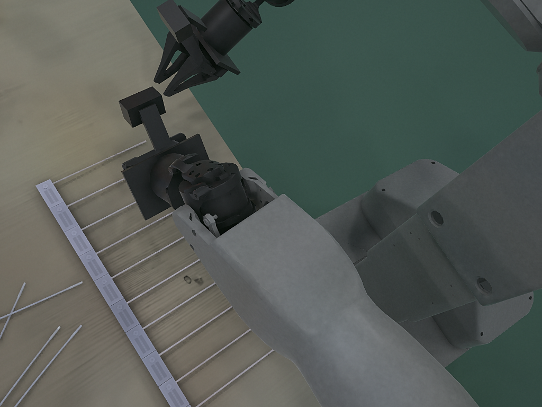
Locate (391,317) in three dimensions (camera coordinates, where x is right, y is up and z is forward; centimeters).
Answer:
(28.1, -26.4, 117.0)

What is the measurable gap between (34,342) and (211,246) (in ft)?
1.046

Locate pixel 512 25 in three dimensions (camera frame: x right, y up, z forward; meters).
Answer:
(0.294, 0.217, 0.613)

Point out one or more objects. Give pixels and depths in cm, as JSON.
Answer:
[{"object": "pale grey tag", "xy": [66, 224], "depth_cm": 66.6}]

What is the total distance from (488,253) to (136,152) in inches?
20.74

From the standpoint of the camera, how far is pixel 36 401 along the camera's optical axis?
59.2 cm

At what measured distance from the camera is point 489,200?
67.1cm

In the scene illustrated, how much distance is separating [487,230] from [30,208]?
624 mm

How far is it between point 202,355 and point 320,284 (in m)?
0.285

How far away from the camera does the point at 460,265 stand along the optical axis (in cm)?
78.0

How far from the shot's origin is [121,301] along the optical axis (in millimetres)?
644

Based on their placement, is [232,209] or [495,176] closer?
[232,209]

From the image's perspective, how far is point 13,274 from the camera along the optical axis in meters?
0.639

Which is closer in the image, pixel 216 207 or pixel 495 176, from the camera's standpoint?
pixel 216 207

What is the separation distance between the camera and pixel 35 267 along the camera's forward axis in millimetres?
648

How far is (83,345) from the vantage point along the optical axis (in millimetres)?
625

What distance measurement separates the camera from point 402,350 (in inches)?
16.16
